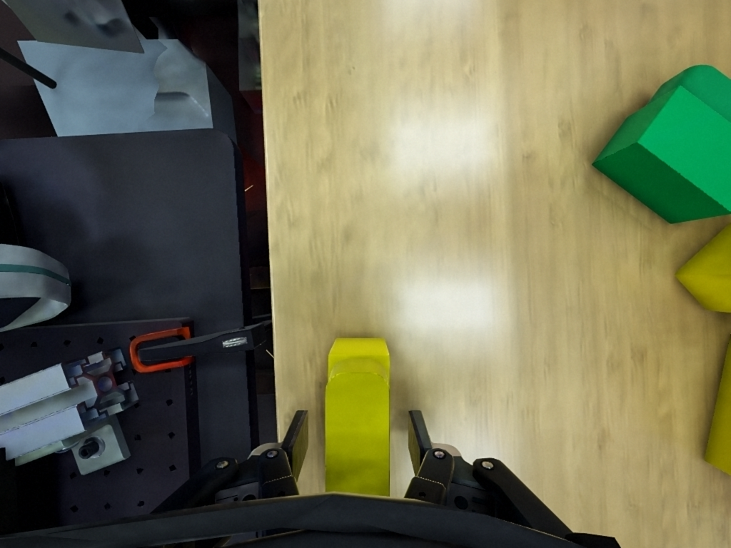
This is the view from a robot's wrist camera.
is the spot at pixel (70, 434) left of the jaws Yes.
left/right + up/down from the tool axis to the spot at pixel (684, 531)
Answer in cm. Leave out the unit. Positive means right and up. [+20.7, -7.3]
Are my fingertips within 30 centimetres of the spot at pixel (585, 514)? Yes.
